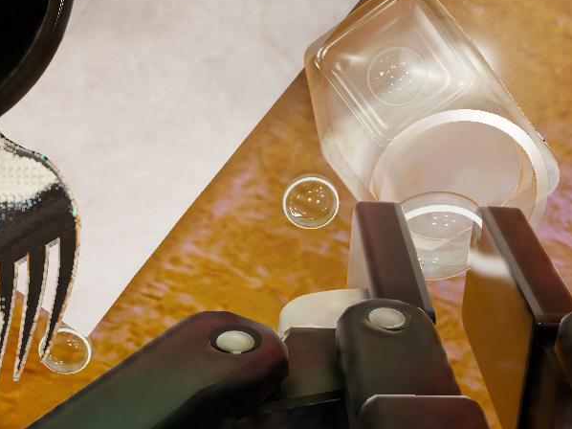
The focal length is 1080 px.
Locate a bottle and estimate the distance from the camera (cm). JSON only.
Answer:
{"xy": [426, 134], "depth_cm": 31.4}

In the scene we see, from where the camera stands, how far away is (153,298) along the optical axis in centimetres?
34.7

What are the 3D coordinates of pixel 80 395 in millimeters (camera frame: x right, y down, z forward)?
(-21, 19, 110)

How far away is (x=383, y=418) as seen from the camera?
103 millimetres

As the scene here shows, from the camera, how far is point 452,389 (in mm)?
115

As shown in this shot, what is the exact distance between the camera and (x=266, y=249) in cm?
34.1

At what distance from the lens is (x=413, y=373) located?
0.117 meters

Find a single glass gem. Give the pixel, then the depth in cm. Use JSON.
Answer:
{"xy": [307, 192], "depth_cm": 32.6}

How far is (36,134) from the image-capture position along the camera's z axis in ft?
1.044

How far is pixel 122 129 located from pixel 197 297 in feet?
0.204

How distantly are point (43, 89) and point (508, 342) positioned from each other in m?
0.202

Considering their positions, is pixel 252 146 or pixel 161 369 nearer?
pixel 161 369

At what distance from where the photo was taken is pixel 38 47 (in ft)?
0.702

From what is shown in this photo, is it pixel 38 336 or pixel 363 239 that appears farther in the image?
pixel 38 336

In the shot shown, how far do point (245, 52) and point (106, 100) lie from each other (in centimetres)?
4.3

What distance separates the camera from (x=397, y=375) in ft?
0.382

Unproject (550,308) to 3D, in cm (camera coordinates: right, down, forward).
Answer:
(3.4, 1.2, 13.9)

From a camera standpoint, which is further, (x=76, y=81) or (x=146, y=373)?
(x=76, y=81)

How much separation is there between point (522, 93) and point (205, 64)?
0.095 m
